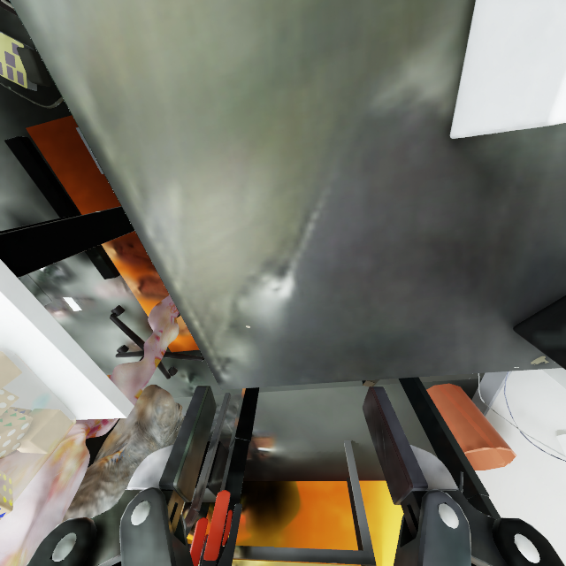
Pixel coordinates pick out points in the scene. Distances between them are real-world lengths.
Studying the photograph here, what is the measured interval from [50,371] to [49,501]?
29.1 cm

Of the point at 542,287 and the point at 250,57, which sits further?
the point at 542,287

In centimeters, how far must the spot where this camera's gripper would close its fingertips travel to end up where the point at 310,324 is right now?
7.3

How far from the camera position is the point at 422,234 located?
14.0cm

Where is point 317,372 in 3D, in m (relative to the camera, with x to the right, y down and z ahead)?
(0.038, 0.098, 0.219)

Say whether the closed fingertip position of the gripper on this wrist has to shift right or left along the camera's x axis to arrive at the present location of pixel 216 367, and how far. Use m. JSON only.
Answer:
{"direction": "left", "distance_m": 0.078}

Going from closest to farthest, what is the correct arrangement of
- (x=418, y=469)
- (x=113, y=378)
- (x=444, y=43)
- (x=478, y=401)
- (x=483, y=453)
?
(x=418, y=469), (x=444, y=43), (x=113, y=378), (x=483, y=453), (x=478, y=401)

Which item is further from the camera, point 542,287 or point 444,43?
point 542,287

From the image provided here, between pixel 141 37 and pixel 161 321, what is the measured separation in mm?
879

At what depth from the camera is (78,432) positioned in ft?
1.56

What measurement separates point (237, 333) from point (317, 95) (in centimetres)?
18.5

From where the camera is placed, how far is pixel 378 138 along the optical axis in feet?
0.37

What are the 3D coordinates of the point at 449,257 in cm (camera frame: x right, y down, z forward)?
(12.2, -1.8, 14.7)

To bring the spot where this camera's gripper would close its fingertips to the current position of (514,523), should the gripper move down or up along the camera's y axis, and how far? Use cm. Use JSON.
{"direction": "down", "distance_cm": 1.8}

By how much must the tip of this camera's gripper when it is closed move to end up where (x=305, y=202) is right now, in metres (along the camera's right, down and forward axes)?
(0.011, -0.108, 0.014)

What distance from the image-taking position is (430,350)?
19.5 centimetres

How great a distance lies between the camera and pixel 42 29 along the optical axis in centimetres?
9.9

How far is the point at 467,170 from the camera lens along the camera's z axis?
0.392ft

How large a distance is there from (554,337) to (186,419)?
0.832ft

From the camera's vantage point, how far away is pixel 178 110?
0.11 metres

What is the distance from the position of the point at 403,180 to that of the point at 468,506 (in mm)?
150

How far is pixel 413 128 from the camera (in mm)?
111

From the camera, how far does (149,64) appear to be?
103mm

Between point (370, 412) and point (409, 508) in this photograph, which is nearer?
point (409, 508)

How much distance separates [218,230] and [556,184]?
0.702 ft

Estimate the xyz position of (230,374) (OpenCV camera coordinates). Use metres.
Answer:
(-0.060, 0.104, 0.228)

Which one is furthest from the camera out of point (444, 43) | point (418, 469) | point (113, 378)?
point (113, 378)
